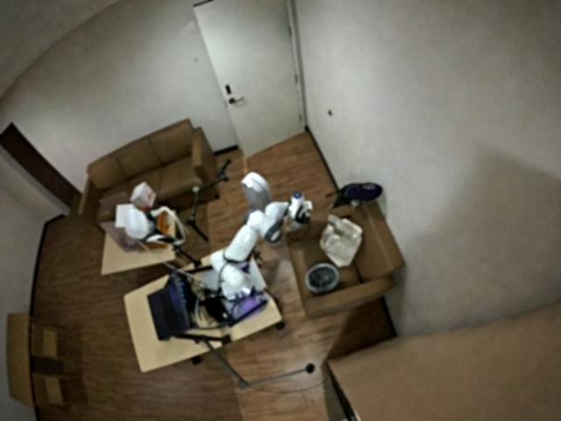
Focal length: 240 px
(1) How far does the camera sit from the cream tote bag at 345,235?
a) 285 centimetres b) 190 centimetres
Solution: b
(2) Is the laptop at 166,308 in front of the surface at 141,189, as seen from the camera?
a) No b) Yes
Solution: b
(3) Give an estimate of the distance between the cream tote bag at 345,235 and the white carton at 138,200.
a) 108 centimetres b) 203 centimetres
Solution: b
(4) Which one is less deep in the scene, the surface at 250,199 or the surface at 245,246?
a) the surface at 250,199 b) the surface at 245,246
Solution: b
